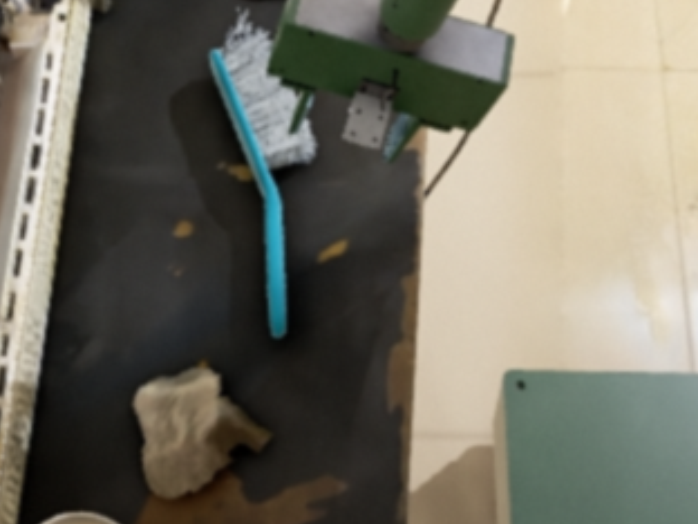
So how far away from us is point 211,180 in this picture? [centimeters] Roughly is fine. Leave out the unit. 118
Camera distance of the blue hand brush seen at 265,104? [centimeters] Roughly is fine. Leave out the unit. 117
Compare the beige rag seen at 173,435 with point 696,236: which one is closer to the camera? beige rag seen at 173,435
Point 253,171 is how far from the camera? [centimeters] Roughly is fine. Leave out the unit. 116
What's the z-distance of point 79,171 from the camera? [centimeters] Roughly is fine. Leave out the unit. 119
